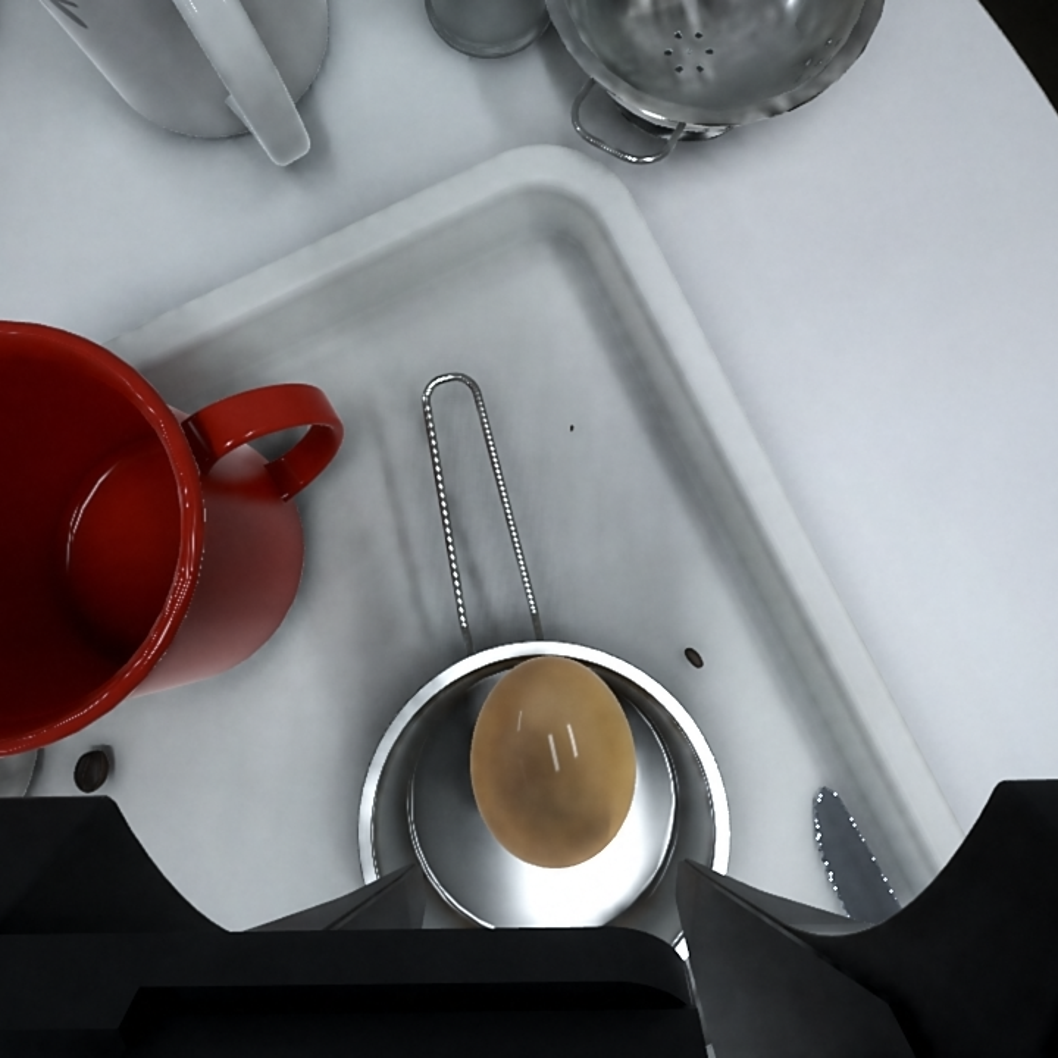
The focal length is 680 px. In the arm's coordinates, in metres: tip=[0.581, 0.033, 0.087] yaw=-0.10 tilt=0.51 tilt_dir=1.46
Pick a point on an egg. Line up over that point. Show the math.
Egg: pixel (582, 769)
Going straight down, the gripper lands at: (548, 844)
Offset right in the picture ~ 0.009 m
Offset up in the picture ~ 0.020 m
Picture right, in the arm's axes = (cos(yaw), sin(yaw)) = (cos(-0.10), sin(-0.10)) = (0.995, -0.100)
Picture up, in the arm's axes = (-sin(yaw), cos(yaw)) = (0.100, 0.995)
Move = offset right * picture right + offset up * picture up = 0.009 * (0.995, -0.100) + 0.020 * (0.100, 0.995) = (0.011, 0.019) m
Goal = tip + move = (0.581, 0.033) + (0.011, 0.019) = (0.592, 0.052) m
Length of the move = sqrt(0.011**2 + 0.019**2) = 0.022 m
Already lined up (within 0.02 m)? 0.022 >= 0.02, so no
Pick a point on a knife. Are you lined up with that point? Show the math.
Knife: pixel (847, 861)
Going straight down, the gripper lands at: (548, 844)
Offset right in the picture ~ 0.091 m
Offset up in the picture ~ -0.021 m
Picture right, in the arm's axes = (cos(yaw), sin(yaw)) = (cos(-0.10), sin(-0.10)) = (0.995, -0.100)
Picture up, in the arm's axes = (-sin(yaw), cos(yaw)) = (0.100, 0.995)
Move = offset right * picture right + offset up * picture up = 0.091 * (0.995, -0.100) + (-0.021) * (0.100, 0.995) = (0.088, -0.030) m
Goal = tip + move = (0.581, 0.033) + (0.088, -0.030) = (0.669, 0.003) m
Length of the move = sqrt(0.088**2 + (-0.030)**2) = 0.093 m
Lined up (within 0.02 m)? 0.093 >= 0.02, so no
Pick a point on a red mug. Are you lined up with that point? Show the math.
Red mug: pixel (156, 551)
Going straight down, the gripper lands at: (548, 844)
Offset right in the picture ~ -0.123 m
Offset up in the picture ~ 0.078 m
Picture right, in the arm's axes = (cos(yaw), sin(yaw)) = (cos(-0.10), sin(-0.10)) = (0.995, -0.100)
Picture up, in the arm's axes = (-sin(yaw), cos(yaw)) = (0.100, 0.995)
Move = offset right * picture right + offset up * picture up = -0.123 * (0.995, -0.100) + 0.078 * (0.100, 0.995) = (-0.115, 0.090) m
Goal = tip + move = (0.581, 0.033) + (-0.115, 0.090) = (0.466, 0.123) m
Length of the move = sqrt((-0.115)**2 + 0.090**2) = 0.146 m
Lined up (within 0.02 m)? 0.146 >= 0.02, so no
